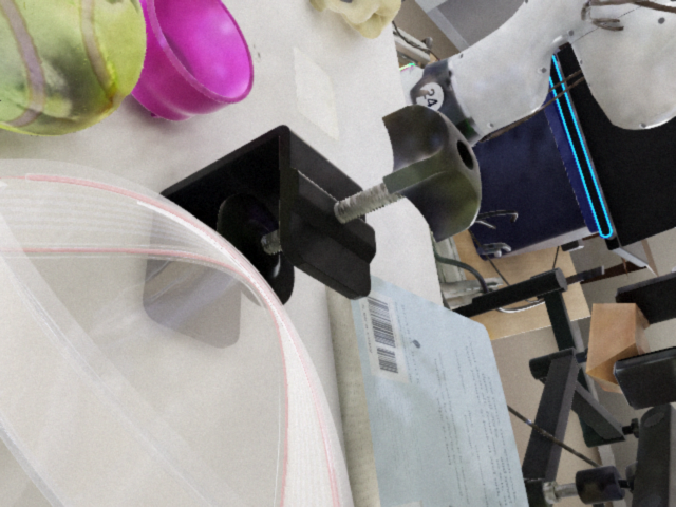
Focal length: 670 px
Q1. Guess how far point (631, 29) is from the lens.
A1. 0.727 metres

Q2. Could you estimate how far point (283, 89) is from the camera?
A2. 0.384 metres

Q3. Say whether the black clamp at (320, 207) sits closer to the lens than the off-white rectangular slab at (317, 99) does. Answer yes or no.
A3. Yes

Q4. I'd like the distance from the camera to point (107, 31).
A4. 0.188 metres

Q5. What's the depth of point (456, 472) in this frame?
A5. 0.366 metres

